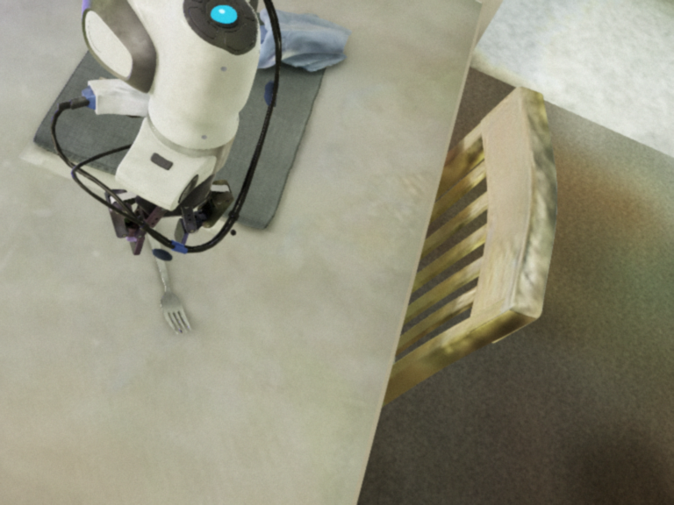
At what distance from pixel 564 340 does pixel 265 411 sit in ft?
4.612

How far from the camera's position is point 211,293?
106.7 centimetres

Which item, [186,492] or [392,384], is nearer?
[186,492]

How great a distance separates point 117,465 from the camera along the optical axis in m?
0.908

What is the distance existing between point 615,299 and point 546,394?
0.431 m

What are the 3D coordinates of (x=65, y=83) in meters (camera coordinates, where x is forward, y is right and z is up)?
(1.183, -0.378, 0.235)

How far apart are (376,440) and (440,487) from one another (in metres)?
0.174

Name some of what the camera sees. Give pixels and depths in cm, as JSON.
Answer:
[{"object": "wooden chair", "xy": [510, 123], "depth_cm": 129.1}, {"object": "blue cloth napkin", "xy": [304, 33], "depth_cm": 132.4}, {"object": "fork", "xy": [170, 302], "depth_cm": 103.8}]

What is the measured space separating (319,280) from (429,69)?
51.3 cm

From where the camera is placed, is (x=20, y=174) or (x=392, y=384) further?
(x=392, y=384)

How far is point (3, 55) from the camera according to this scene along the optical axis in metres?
1.175

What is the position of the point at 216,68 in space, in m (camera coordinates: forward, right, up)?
(0.726, -0.103, 0.157)

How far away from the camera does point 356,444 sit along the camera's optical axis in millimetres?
1012

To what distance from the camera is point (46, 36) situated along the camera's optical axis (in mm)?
1221

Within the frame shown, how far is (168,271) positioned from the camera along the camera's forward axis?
1065 mm

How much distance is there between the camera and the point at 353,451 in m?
1.005

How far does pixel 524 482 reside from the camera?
1946mm
